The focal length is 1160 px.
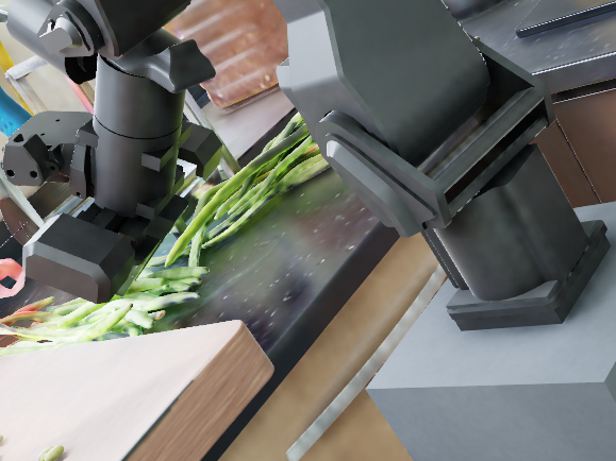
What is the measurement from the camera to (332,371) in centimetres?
73.4

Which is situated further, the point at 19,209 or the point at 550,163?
the point at 19,209

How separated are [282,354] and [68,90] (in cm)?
65.5

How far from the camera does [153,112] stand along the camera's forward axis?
2.380ft

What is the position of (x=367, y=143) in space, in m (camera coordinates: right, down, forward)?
(0.026, -0.038, 0.509)

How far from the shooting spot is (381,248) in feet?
2.427

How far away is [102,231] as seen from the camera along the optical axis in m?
0.746

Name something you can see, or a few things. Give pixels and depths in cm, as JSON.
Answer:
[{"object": "green bean pod", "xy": [248, 184], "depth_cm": 91.0}]

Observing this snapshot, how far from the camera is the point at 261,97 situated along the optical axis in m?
1.107

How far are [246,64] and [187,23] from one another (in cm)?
6.7

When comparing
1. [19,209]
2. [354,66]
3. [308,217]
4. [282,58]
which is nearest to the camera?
[354,66]

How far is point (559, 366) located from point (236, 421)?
213mm

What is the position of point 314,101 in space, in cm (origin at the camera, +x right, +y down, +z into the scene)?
(0.3, -5.9, 53.2)

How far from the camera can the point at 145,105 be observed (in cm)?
72.0

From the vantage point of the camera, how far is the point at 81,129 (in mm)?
751

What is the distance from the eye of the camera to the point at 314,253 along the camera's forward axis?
75.9cm

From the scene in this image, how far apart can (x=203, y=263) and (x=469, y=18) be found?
1.135 ft

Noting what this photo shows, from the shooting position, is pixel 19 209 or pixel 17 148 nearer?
pixel 17 148
